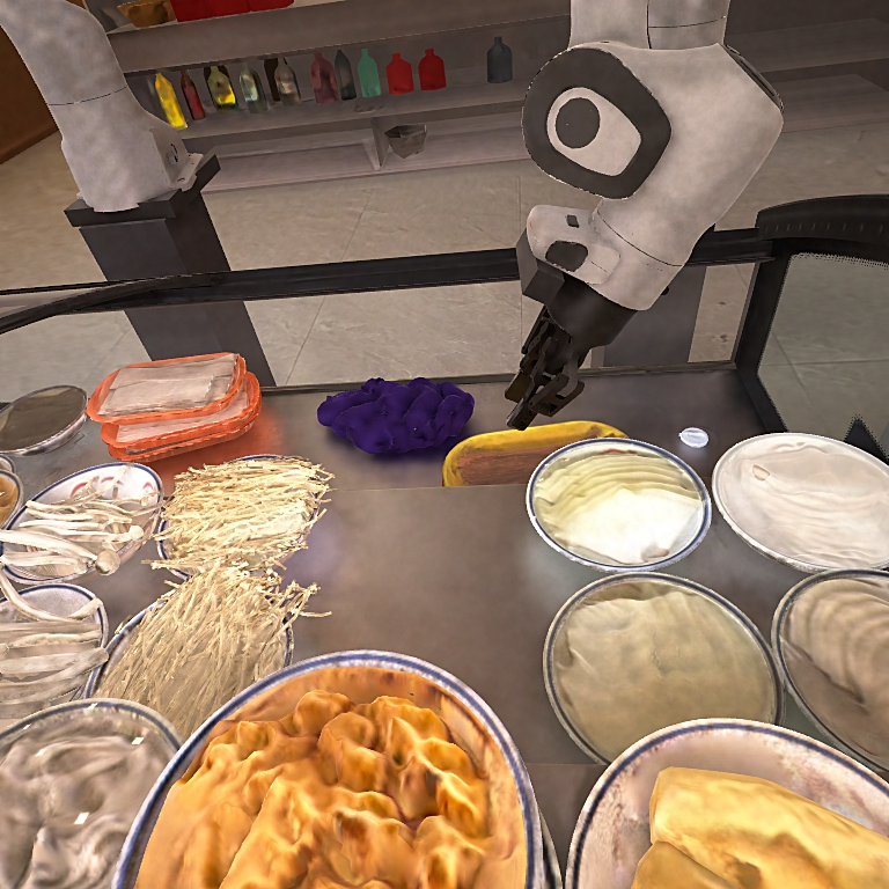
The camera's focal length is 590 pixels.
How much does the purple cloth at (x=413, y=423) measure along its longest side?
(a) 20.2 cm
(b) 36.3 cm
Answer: (a)
